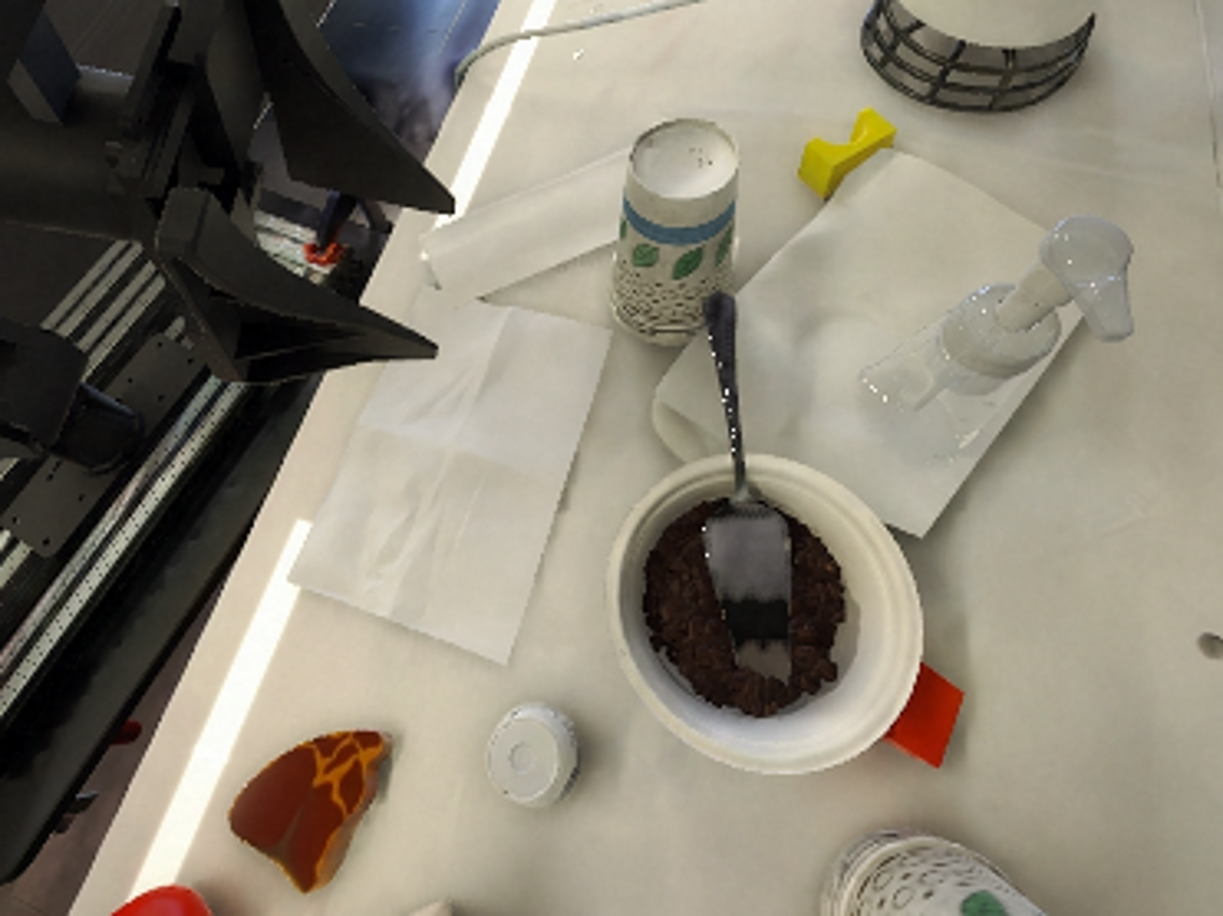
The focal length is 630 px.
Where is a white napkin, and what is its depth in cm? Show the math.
Position in the image: (492, 482)
Endpoints: (396, 622), (501, 306)
Size in pixels = sqrt((501 - 396)**2 + (622 - 306)**2) = 333 px
Real size ~ 23.3 cm
Distance = focal length * real size / size in pixels = 630 * 23.3 / 333 = 44.1 cm
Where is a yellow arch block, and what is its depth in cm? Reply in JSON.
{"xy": [875, 130], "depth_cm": 46.6}
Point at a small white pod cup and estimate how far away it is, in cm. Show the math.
Position in the image: (535, 752)
Endpoints: (532, 702), (532, 807)
Size in pixels = 807 - 702 = 105 px
Real size ~ 5.4 cm
Distance = focal length * real size / size in pixels = 630 * 5.4 / 105 = 32.4 cm
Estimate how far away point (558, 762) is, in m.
0.31
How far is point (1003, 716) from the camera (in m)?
0.34
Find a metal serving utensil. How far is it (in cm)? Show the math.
Position in the image: (759, 555)
Endpoints: (706, 296), (769, 675)
Size in pixels = sqrt((769 - 706)**2 + (675 - 296)**2) = 384 px
Real size ~ 21.0 cm
Distance = focal length * real size / size in pixels = 630 * 21.0 / 384 = 34.5 cm
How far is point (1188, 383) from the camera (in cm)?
39.4
